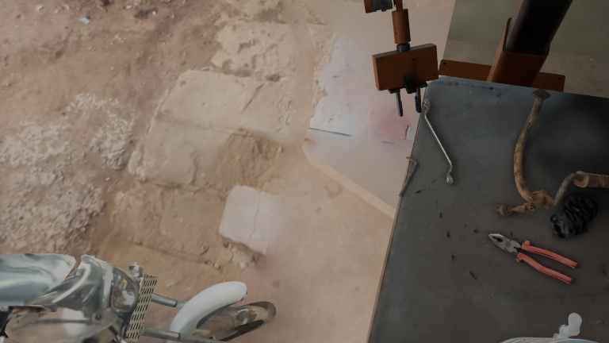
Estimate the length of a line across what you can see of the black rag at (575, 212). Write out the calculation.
Physical size ~ 13.4 cm
Edge pixels: (559, 237), (589, 194)
Size in pixels = sqrt((589 - 559)**2 + (237 - 194)**2) = 52 px
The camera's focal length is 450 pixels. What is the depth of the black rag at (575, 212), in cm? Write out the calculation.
Depth = focal length * physical size / size in pixels = 450 * 13.4 / 52 = 116.0 cm
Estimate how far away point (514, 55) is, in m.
1.49
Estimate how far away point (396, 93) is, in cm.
120.3
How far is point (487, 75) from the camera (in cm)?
216.0
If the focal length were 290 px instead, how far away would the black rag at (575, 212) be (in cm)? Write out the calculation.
Depth = focal length * physical size / size in pixels = 290 * 13.4 / 52 = 74.7 cm
